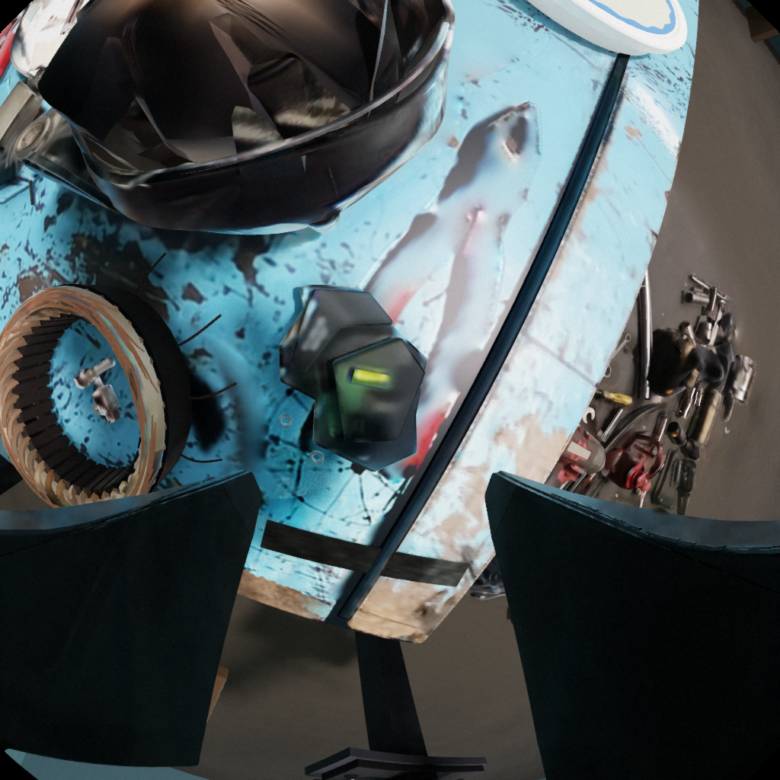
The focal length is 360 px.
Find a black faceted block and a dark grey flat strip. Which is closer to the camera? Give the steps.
Black faceted block: pixel (372, 414), depth ≈ 14.6 cm
Dark grey flat strip: pixel (324, 544), depth ≈ 17.7 cm
Compare the depths: 14.6 < 17.7
Closer: black faceted block
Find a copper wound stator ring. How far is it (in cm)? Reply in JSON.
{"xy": [120, 312], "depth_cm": 11.1}
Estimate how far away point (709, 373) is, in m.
0.54
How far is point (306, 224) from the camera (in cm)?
10.3
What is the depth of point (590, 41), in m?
0.13
